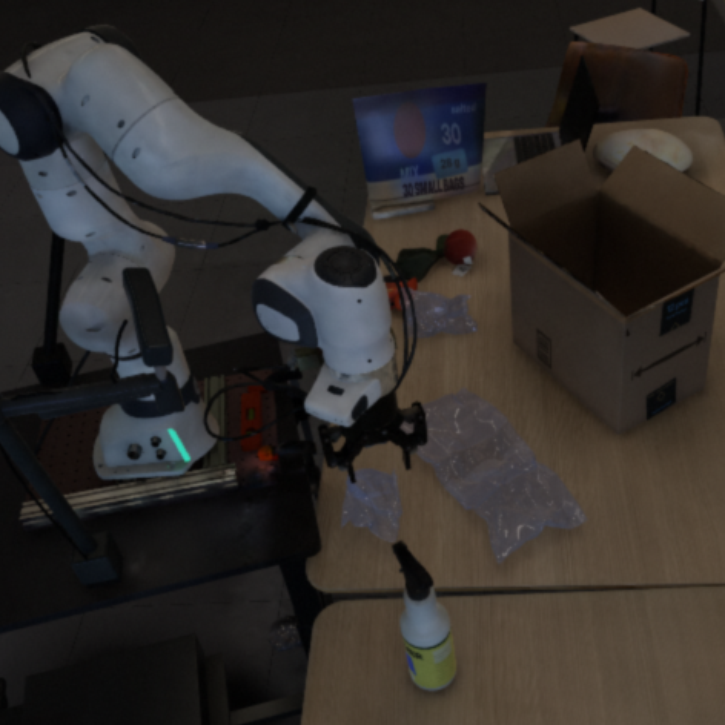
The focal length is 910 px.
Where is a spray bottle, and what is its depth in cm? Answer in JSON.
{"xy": [432, 645], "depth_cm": 121.9}
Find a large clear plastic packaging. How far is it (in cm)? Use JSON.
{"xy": [498, 458], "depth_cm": 158.2}
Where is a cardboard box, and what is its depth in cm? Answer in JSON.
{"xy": [633, 284], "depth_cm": 174.1}
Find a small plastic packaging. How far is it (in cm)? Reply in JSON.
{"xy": [364, 503], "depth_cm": 146.7}
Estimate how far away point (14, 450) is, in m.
1.20
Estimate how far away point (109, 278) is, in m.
1.32
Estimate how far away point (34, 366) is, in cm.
179.3
